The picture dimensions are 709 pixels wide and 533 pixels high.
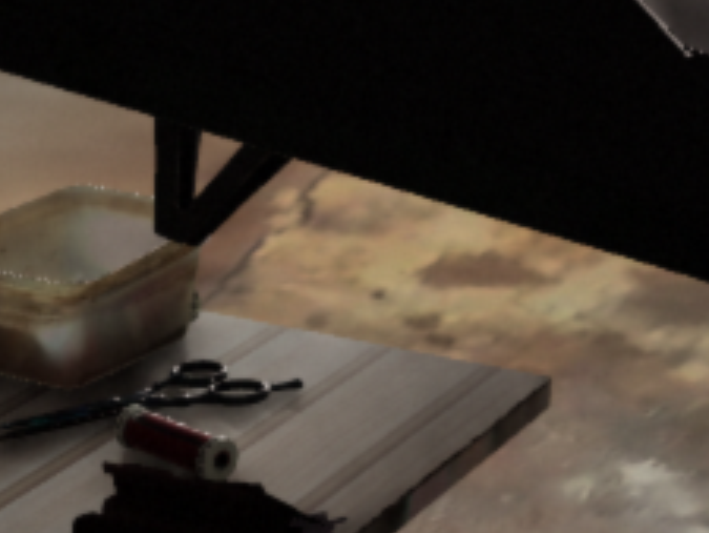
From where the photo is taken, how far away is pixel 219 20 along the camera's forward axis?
2.556ft

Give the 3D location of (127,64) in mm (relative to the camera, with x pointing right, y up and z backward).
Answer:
(-61, 54, -779)

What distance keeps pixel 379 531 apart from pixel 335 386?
153mm

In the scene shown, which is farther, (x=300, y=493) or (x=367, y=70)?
(x=300, y=493)

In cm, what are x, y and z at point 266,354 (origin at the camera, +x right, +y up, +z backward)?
(-4.3, -4.3, -140.5)

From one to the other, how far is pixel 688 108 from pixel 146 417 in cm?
46.8

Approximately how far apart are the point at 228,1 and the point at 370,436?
549 millimetres

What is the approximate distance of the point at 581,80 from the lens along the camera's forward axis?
2.743 feet

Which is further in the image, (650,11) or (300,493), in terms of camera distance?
(300,493)

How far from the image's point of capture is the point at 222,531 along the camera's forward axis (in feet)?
3.794

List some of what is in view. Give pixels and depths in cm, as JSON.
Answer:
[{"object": "translucent plastic tub", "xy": [14, 253], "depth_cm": 142.3}, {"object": "red thread spool", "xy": [206, 446], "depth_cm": 123.9}]

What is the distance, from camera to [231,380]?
135.0 centimetres

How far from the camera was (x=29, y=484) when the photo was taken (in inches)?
48.83

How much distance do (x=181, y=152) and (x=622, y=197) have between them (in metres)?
0.484

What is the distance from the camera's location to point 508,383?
1.378 meters

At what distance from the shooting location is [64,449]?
4.198 ft

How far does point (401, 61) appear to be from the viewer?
2.650 ft

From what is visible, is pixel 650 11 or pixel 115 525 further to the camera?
pixel 115 525
